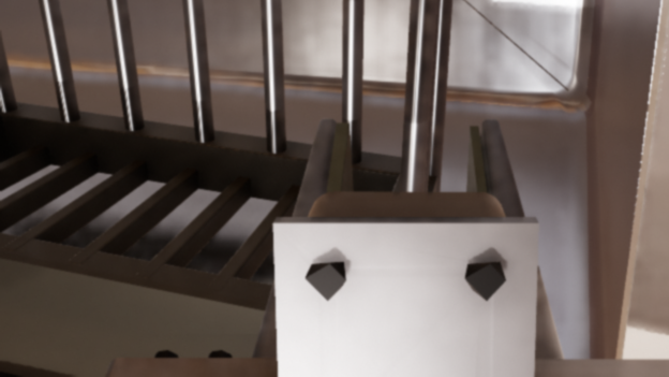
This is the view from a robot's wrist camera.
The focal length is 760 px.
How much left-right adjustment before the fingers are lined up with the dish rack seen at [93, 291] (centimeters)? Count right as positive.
-9.1

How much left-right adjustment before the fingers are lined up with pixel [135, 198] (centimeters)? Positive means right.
-11.2

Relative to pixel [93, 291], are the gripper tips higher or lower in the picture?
higher

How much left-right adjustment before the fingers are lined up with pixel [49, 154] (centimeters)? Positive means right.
-14.3

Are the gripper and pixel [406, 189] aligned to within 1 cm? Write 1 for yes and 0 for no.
0

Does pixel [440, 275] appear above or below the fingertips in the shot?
below

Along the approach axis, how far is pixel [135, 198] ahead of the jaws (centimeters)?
9.5

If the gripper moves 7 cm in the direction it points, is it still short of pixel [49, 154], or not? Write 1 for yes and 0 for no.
1

